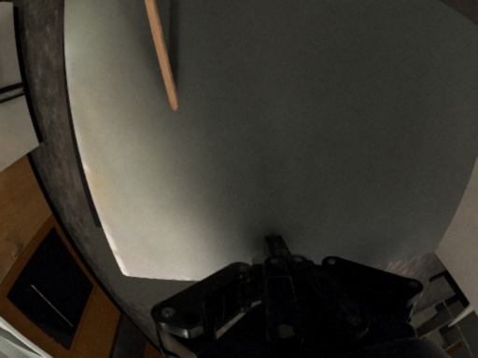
You point straight at the point at (134, 271) after moving 11.6 cm left and 3.2 cm down.
You point straight at the point at (182, 284) after moving 12.3 cm left and 18.6 cm down.
You point straight at the point at (63, 117) after moving 25.4 cm left and 12.1 cm up.
